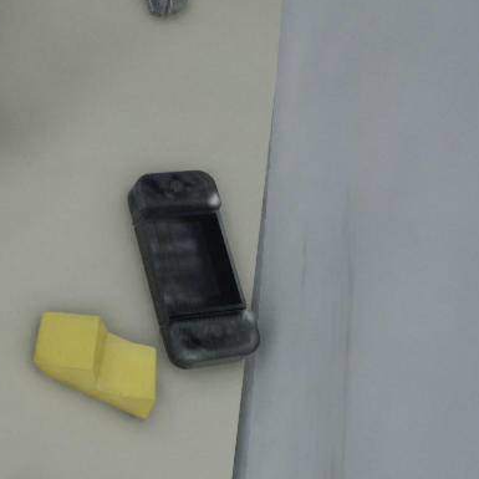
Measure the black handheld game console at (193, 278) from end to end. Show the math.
True size ≈ 20.8 cm
Edge pixels: (163, 171), (218, 365)
Size in pixels = √((218 - 163)² + (365 - 171)²) = 202 px
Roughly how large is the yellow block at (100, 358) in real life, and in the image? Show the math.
True size ≈ 12.0 cm
Edge pixels: (38, 331), (155, 383)
Size in pixels = √((155 - 38)² + (383 - 331)²) = 128 px
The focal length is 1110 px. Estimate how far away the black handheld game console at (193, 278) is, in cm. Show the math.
Distance = focal length × true size / size in pixels = 1110 × 20.8 / 202 = 114.3 cm
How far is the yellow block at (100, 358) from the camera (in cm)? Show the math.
Distance = focal length × true size / size in pixels = 1110 × 12.0 / 128 = 104.1 cm
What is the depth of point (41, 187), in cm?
114.3
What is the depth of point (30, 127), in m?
1.170
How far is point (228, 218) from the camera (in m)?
1.200
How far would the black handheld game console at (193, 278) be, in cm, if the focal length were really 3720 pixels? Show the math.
Distance = focal length × true size / size in pixels = 3720 × 20.8 / 202 = 383.0 cm
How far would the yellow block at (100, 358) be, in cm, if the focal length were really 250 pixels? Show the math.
Distance = focal length × true size / size in pixels = 250 × 12.0 / 128 = 23.4 cm
